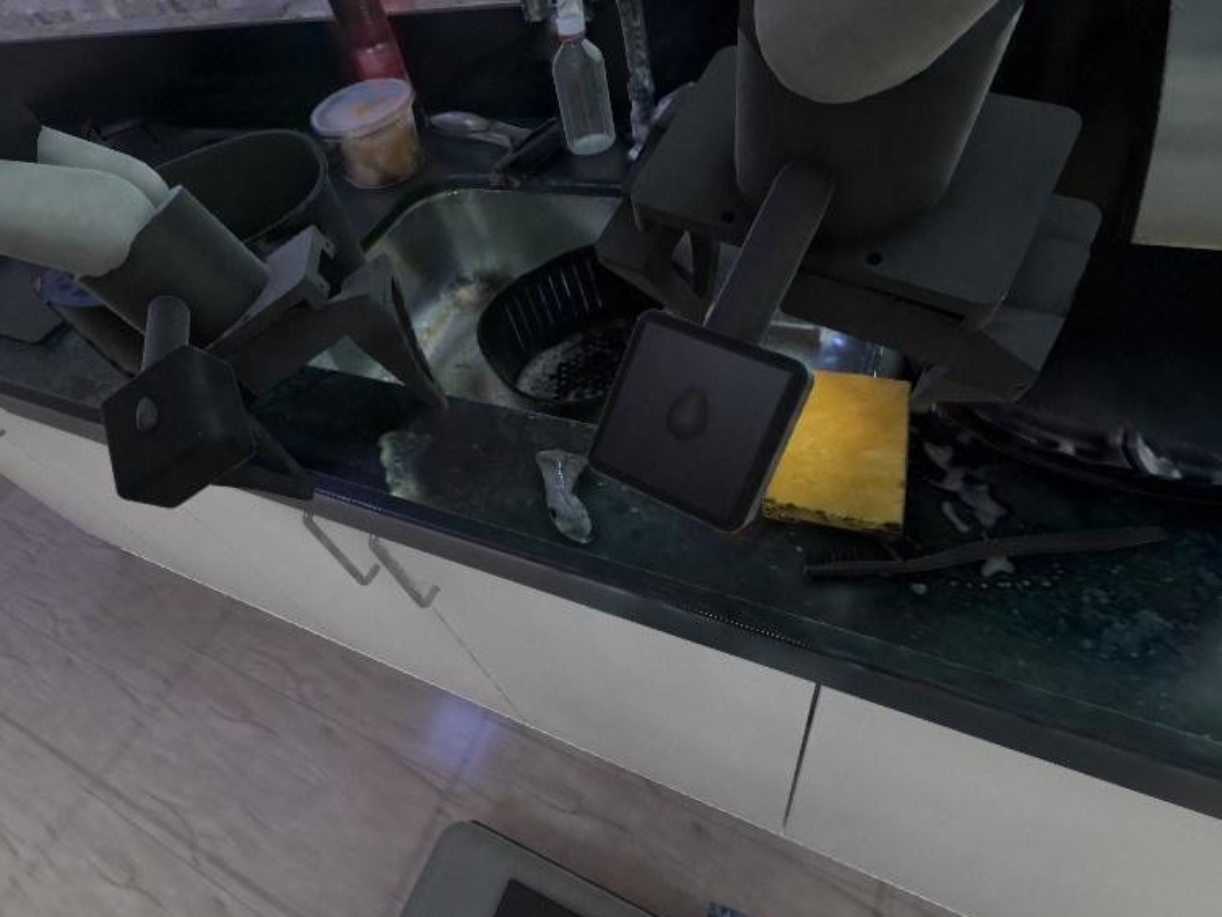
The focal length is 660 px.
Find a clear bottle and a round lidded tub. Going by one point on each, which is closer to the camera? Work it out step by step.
Clear bottle: pixel (585, 88), depth ≈ 66.7 cm
Round lidded tub: pixel (379, 168), depth ≈ 75.4 cm
Comparison: 66.7 < 75.4
Answer: clear bottle
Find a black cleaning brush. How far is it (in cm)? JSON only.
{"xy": [1079, 542], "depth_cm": 34.5}
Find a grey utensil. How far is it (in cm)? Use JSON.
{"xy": [524, 140], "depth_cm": 74.0}
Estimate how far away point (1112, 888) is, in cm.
54.4
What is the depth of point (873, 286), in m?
0.170
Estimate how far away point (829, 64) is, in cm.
12.4
